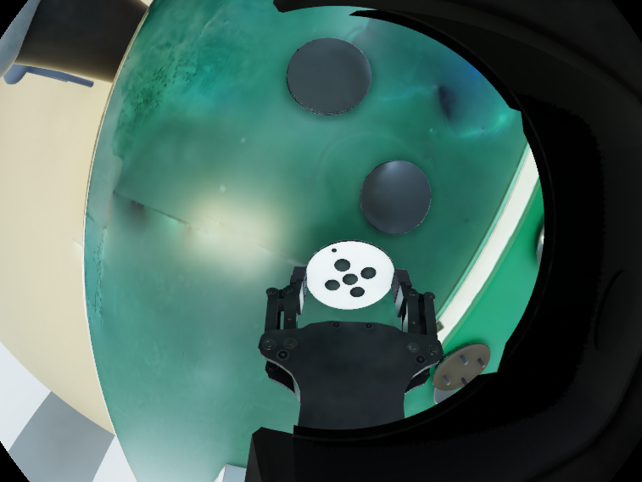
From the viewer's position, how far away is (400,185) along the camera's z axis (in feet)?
0.671

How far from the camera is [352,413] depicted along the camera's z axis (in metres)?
0.087

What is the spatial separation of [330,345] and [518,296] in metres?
0.276

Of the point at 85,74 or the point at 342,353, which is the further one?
the point at 85,74

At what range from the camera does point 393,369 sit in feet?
0.340

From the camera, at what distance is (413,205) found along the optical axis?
210 mm

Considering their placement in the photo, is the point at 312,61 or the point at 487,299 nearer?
the point at 312,61

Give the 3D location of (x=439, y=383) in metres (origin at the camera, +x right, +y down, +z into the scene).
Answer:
(0.157, 0.189, 0.283)

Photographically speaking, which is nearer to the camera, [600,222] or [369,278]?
[600,222]

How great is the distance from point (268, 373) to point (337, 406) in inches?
1.93

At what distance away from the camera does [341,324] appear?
5.02 inches

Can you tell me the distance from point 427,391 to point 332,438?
371 mm

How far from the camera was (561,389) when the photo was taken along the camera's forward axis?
12 mm

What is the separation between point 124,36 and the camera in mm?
174

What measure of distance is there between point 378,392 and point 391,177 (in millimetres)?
161

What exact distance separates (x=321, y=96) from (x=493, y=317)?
0.302 meters

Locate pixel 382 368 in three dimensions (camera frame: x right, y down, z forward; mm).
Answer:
(28, 57, 104)

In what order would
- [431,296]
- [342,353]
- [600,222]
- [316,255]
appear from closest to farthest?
[600,222], [342,353], [431,296], [316,255]

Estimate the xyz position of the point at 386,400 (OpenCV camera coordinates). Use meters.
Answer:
(0.027, 0.066, 0.091)

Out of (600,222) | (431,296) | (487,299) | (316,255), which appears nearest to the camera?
(600,222)

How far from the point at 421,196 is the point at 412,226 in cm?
2.7

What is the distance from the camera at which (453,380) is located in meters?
0.284

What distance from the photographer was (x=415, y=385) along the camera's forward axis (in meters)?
0.116
